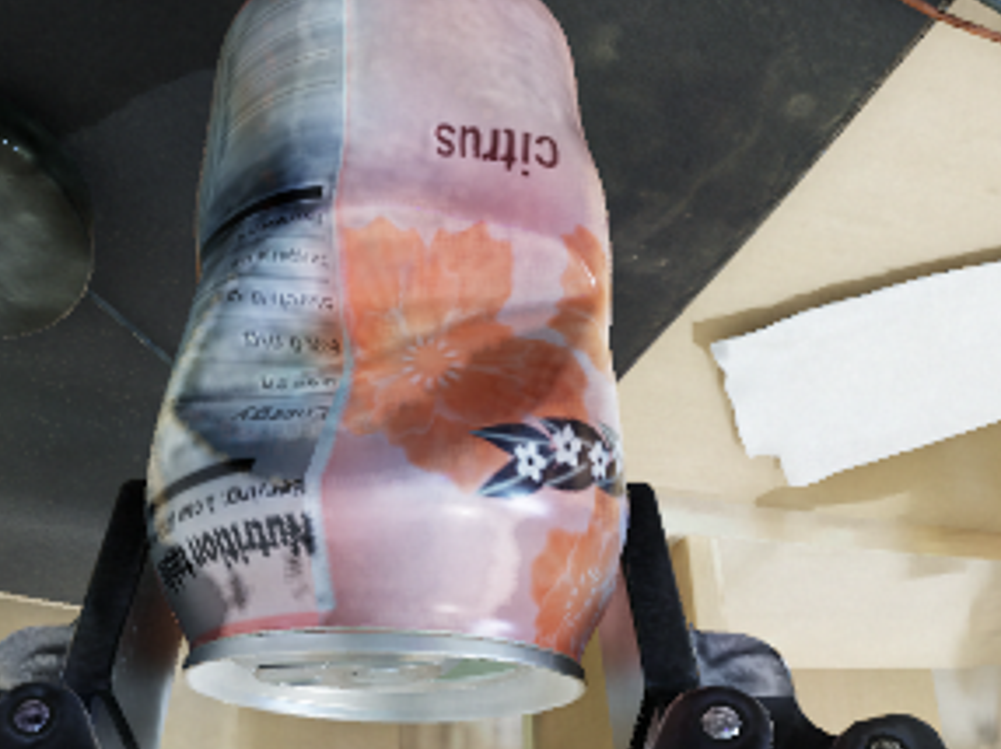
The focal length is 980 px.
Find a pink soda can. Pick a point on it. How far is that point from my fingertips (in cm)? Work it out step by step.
Where the fingertips would meet: pixel (390, 501), depth ≈ 14.7 cm
Pink soda can: pixel (407, 376), depth ≈ 12.2 cm
Ahead = object depth - fingertip depth = 12.2 - 14.7 = -2.5 cm
Right of the fingertips ≈ 0.3 cm
Down from the fingertips ≈ -1.9 cm
Distance = √(ahead² + right² + down²) = √((-2.5)² + 0.3² + (-1.9)²) = 3.2 cm
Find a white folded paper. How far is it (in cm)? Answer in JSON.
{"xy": [880, 386], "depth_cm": 40.9}
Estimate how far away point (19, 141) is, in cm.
26.4
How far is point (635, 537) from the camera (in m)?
0.126
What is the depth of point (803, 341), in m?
0.368
